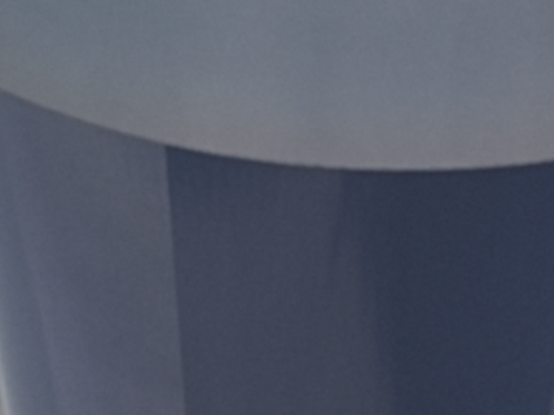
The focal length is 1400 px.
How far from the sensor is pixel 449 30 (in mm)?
70

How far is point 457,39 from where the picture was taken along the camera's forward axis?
0.070 meters

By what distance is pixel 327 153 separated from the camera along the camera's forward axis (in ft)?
0.247

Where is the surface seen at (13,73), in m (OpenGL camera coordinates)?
(-0.015, 0.008, -0.079)

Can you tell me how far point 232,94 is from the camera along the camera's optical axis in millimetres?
74

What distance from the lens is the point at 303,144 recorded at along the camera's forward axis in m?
0.075

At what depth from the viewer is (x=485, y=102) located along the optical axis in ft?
0.240

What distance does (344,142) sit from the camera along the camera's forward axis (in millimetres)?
75

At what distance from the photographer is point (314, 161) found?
2.99 inches

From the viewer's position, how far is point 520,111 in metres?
0.074

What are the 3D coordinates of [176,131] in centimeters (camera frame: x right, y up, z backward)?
(-0.5, 0.4, -7.7)
